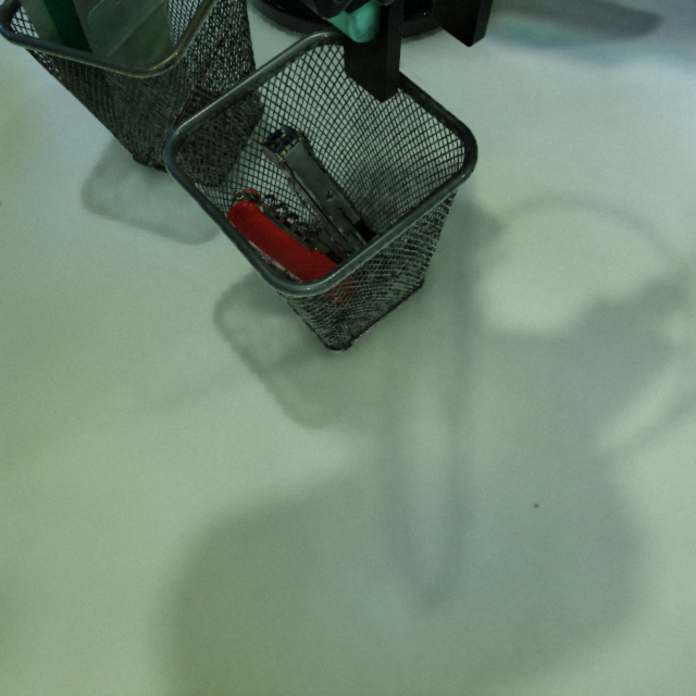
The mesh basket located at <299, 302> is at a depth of 9 inches.
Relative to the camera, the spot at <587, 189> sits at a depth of 13 inches.
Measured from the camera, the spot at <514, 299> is 12 inches away.
